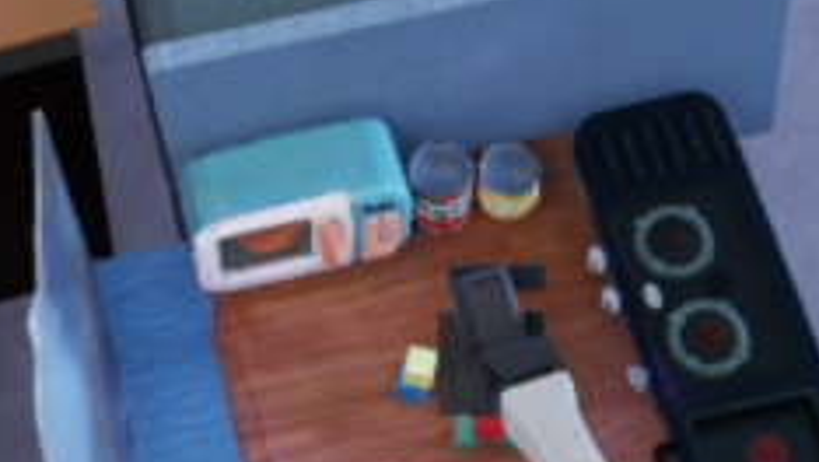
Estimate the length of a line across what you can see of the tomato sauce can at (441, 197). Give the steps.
Physical size: about 9.4 cm
Opposite edges: (437, 143), (444, 230)
Size in pixels = sqrt((444 - 437)^2 + (230 - 143)^2) = 87 px
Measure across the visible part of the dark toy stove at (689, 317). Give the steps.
Physical size: about 18.5 cm
Opposite edges: (627, 338), (793, 282)
Size in pixels = sqrt((793 - 627)^2 + (338 - 282)^2) = 175 px
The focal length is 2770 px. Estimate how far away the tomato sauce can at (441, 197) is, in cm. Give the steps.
Distance from the camera = focal length * physical size / size in pixels = 2770 * 9.4 / 87 = 299.3 cm
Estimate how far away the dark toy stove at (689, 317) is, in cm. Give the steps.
Distance from the camera = focal length * physical size / size in pixels = 2770 * 18.5 / 175 = 292.8 cm
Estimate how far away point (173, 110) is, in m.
2.801
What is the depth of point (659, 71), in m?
2.968
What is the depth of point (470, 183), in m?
2.916
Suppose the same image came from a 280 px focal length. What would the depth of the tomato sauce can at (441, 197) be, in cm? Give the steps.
Distance from the camera = focal length * physical size / size in pixels = 280 * 9.4 / 87 = 30.3 cm
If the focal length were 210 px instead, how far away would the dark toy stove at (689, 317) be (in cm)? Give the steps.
Distance from the camera = focal length * physical size / size in pixels = 210 * 18.5 / 175 = 22.2 cm
